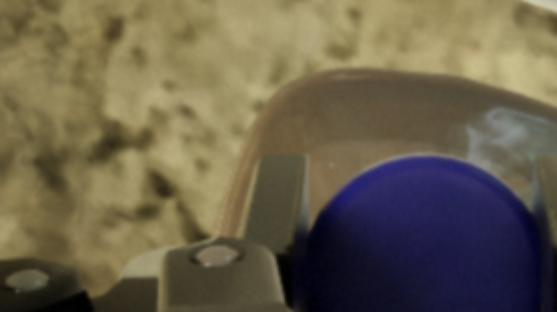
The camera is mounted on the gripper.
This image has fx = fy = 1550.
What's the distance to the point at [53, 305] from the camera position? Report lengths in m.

0.15 meters

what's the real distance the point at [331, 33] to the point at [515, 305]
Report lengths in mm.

235 millimeters

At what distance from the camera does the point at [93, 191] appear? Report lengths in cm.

41 centimeters

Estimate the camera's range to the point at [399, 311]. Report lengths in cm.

18 centimeters

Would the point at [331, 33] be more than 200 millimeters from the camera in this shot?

Yes

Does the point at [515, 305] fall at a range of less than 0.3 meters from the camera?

Yes

